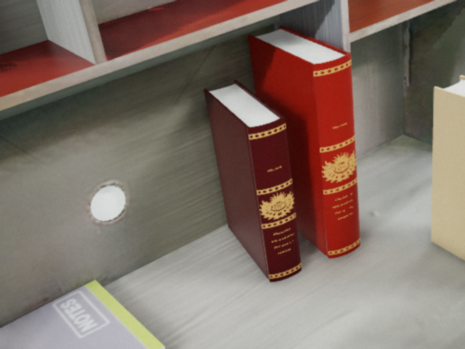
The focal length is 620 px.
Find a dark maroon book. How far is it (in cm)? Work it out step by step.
Position in the image: (240, 140)
Endpoints: (240, 83), (275, 281)
Span in pixels = √((275 - 240)² + (281 - 83)²) = 201 px
Physical span ≈ 26.3 cm
Depth = focal length × physical span / span in pixels = 620 × 26.3 / 201 = 81.1 cm
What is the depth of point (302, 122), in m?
0.768
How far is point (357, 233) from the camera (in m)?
0.834
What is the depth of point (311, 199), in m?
0.820
